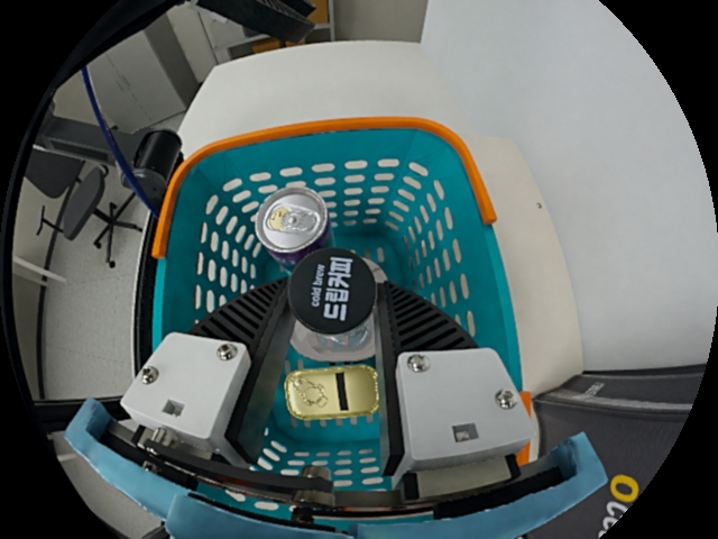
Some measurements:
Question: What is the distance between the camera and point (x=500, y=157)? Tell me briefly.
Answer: The distance between the lens and point (x=500, y=157) is 392 millimeters.

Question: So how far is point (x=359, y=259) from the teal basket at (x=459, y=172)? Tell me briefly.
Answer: Measured point to point, point (x=359, y=259) and the teal basket at (x=459, y=172) are 138 millimeters apart.

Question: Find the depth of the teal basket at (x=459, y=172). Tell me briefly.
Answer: From where the picture was taken, the teal basket at (x=459, y=172) is about 186 millimeters away.

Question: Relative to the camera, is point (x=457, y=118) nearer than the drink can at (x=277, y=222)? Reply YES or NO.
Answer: NO

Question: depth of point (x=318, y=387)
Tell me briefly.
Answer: Measured from the camera, point (x=318, y=387) is 231 millimeters away.

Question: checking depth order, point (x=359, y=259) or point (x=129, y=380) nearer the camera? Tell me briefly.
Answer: Checking point (x=359, y=259) against point (x=129, y=380), the one with less depth is point (x=359, y=259).

